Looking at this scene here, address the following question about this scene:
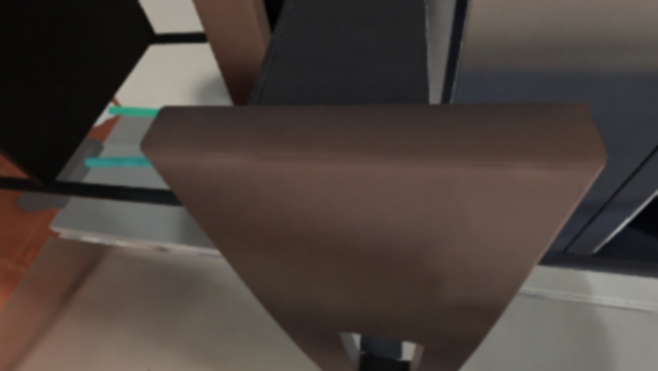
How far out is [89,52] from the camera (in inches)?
24.15

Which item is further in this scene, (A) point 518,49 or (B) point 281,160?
(A) point 518,49

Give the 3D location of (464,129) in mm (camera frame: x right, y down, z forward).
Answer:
(18, -8, 53)

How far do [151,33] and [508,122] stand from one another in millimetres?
897

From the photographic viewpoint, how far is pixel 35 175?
21.00 inches

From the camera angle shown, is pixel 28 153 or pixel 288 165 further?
pixel 28 153

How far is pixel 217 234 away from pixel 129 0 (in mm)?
821

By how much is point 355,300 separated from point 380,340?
20.3 cm

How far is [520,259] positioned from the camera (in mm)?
68

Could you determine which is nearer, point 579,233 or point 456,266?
point 456,266

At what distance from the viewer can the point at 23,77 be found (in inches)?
19.72

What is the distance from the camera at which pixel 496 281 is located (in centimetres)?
7.6

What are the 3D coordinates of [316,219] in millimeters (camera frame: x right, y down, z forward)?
(-3, 6, 68)

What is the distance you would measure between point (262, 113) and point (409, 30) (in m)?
0.07

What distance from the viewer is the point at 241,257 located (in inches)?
3.52

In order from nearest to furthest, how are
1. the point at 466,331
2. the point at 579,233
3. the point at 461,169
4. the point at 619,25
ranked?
the point at 461,169
the point at 466,331
the point at 619,25
the point at 579,233

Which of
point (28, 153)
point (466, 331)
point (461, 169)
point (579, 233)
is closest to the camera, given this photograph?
point (461, 169)

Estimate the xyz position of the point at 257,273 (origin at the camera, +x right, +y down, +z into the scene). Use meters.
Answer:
(-0.020, 0.023, 0.096)

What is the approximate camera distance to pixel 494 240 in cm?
6.4

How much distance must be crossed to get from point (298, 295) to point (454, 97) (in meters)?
0.16

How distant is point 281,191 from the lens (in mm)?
62

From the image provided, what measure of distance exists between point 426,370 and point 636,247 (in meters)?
0.28

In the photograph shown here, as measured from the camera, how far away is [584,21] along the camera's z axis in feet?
0.56
